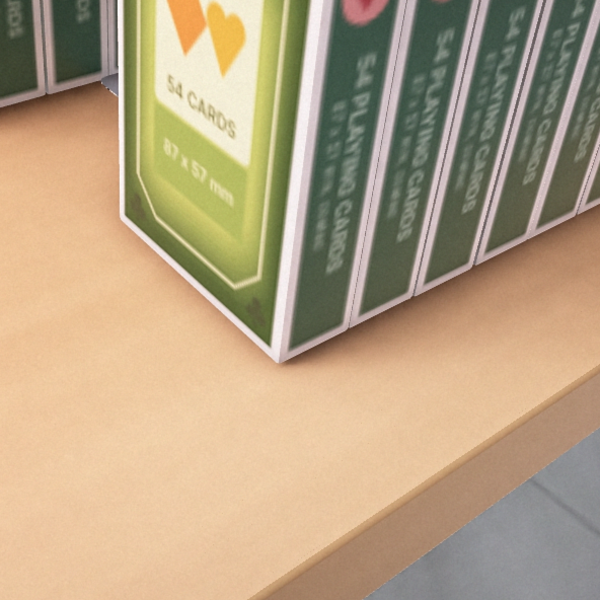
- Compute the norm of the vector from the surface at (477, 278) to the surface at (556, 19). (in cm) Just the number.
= 6.0
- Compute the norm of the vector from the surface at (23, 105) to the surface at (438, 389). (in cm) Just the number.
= 13.9
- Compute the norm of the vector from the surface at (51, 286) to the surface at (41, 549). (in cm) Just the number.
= 6.6
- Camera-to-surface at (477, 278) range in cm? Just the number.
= 23.0
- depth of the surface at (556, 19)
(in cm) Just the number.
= 19.7
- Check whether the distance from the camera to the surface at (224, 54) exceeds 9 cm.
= Yes.
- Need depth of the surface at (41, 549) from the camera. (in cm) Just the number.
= 16.3
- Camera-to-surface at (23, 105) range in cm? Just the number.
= 26.7
